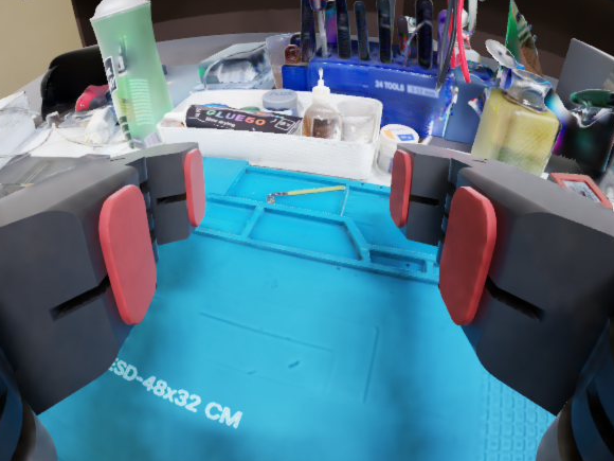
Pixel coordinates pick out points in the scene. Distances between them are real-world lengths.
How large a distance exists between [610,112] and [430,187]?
1.013 feet

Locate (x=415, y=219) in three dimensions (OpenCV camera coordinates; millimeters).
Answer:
(46, -5, 132)

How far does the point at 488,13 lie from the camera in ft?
1.961

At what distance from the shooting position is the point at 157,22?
0.802 meters

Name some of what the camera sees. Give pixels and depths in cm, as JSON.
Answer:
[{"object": "yellowish liquid bottle", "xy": [531, 129], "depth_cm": 20.7}, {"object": "black glue tube", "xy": [260, 123], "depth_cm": 27.6}, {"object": "green spray can", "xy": [129, 61], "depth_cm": 25.6}]

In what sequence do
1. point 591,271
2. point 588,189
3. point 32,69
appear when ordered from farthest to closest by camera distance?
point 32,69 > point 588,189 > point 591,271

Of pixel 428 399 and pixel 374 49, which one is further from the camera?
pixel 374 49

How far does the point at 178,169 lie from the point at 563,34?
98.9cm

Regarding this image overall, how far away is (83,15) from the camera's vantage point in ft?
2.216

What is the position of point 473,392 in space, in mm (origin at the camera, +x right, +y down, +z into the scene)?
(92, 88, 144)

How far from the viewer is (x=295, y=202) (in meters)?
0.253

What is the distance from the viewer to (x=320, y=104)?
26.1cm

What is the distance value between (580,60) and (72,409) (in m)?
0.664

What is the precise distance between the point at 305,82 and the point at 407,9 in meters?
0.578

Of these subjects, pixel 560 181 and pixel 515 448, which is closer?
pixel 515 448

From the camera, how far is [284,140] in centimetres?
26.3

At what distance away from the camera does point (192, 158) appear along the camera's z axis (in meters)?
0.130

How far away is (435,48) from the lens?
0.390 meters
